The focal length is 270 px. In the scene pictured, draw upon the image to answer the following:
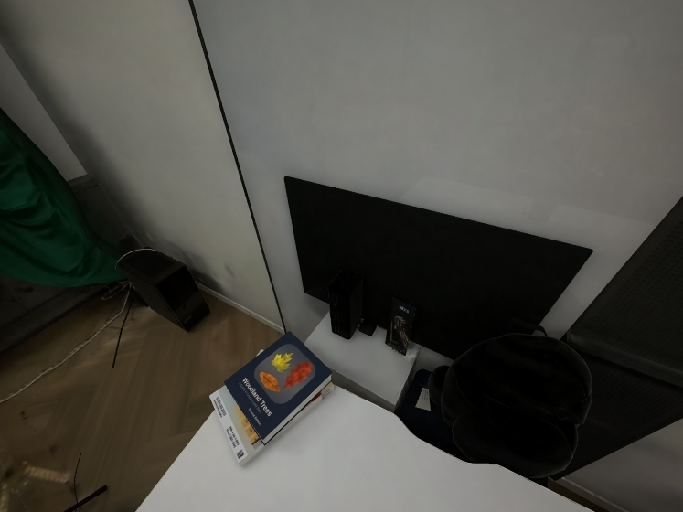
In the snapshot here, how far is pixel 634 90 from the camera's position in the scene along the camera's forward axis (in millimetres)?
449

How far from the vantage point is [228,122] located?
3.115ft

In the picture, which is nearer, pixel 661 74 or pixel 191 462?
pixel 661 74

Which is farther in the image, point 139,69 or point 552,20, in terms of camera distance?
point 139,69

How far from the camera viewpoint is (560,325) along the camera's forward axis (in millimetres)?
751

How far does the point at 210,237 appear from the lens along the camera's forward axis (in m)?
1.564

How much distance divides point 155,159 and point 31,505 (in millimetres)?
1656

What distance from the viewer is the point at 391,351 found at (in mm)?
1101

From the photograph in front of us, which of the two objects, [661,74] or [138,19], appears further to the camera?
[138,19]

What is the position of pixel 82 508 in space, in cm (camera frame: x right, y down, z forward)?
(-112.7, 110.1, 117.1)

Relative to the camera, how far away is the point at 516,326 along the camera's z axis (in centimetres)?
74.1

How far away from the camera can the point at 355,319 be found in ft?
3.645

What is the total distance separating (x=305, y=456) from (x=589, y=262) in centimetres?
82.0

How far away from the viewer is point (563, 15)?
441 millimetres

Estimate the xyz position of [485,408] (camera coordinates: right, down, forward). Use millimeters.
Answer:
(388, 410, 740)

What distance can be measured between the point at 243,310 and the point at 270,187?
1193mm

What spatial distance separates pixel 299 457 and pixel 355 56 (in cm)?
97.7
